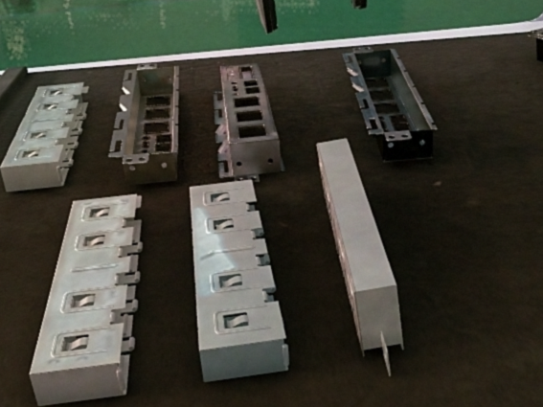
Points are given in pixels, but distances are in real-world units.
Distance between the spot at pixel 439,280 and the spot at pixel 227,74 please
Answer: 22.4 cm.
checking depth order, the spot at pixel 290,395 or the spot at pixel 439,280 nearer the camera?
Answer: The spot at pixel 290,395.
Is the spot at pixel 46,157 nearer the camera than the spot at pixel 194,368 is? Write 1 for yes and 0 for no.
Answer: 0
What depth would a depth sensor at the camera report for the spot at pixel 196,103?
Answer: 47.3 cm.
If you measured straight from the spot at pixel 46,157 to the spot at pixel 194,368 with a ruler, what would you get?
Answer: 17.0 cm.
